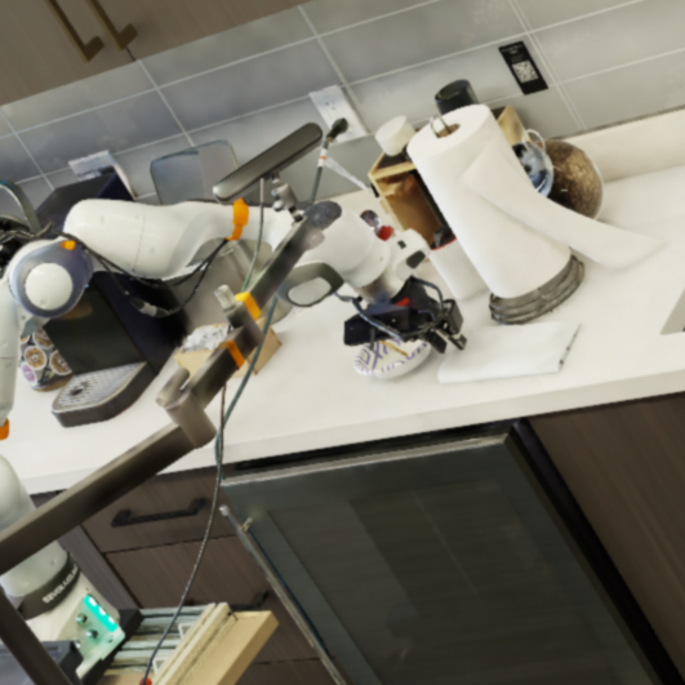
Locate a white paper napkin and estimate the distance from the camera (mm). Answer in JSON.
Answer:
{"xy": [484, 343], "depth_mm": 3525}

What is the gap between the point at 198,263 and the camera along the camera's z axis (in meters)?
4.044

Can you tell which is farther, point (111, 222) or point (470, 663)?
point (470, 663)

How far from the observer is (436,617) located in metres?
3.718

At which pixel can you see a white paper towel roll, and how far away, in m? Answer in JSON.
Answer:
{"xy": [505, 256], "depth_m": 3.500}

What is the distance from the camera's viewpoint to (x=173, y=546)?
4.031 metres

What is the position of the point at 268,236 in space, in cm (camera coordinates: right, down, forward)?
(-11.5, -16.5, 347.8)

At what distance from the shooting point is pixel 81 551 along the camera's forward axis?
4164mm

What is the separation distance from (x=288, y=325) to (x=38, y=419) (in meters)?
0.575

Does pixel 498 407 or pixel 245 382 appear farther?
pixel 245 382

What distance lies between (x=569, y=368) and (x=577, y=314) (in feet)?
0.516

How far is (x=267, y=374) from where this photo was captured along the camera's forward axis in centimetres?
389.6

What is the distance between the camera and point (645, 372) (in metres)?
3.222

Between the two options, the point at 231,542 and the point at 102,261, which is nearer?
the point at 102,261

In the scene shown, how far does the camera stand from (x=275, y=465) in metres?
3.714

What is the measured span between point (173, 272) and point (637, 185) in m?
0.860

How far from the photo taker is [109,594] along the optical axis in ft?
13.821

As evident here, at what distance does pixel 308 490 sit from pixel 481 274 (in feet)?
1.509

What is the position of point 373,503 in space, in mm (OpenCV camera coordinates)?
(50, 261, 3607)
